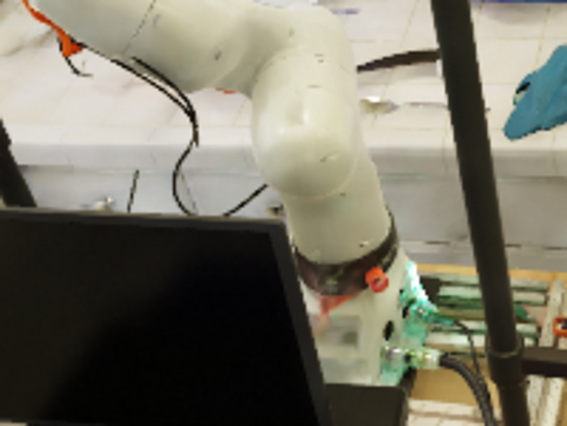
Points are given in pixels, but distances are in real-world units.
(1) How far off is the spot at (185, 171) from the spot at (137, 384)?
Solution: 0.82 metres
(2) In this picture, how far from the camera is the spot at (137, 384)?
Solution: 1.07 metres
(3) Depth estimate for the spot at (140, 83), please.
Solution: 1.95 metres
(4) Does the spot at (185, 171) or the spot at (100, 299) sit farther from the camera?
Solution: the spot at (185, 171)
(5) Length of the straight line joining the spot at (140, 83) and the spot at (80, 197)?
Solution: 0.22 metres
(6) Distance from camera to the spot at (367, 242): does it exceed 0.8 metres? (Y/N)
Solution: Y
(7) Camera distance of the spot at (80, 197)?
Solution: 1.98 metres
